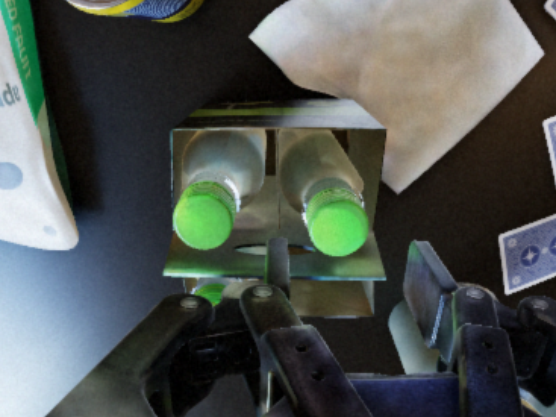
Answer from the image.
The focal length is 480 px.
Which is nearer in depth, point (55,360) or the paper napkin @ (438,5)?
paper napkin @ (438,5)
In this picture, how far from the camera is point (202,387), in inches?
4.7
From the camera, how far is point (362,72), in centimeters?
32.9
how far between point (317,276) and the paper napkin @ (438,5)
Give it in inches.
8.9
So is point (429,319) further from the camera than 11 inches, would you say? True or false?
False
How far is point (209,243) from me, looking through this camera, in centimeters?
19.8
